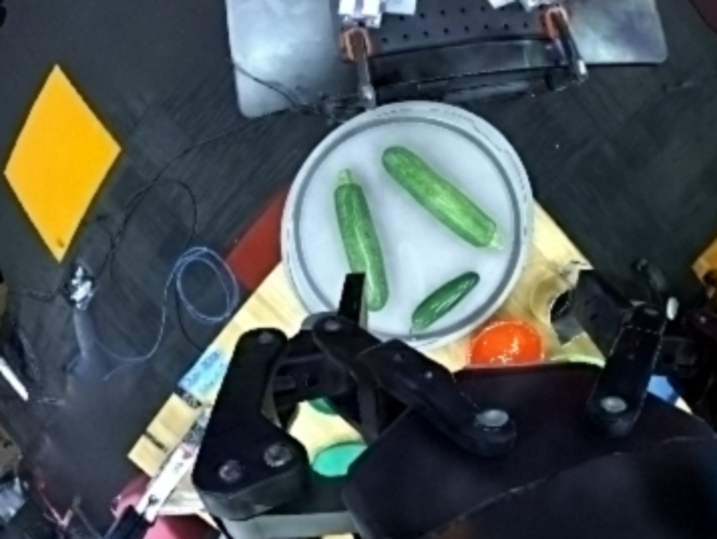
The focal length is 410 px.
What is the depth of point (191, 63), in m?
1.16
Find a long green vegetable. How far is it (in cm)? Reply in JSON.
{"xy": [352, 204], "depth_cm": 49.6}
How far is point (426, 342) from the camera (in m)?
0.57
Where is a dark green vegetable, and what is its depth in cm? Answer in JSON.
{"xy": [462, 286], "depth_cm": 53.8}
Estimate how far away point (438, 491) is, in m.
0.06
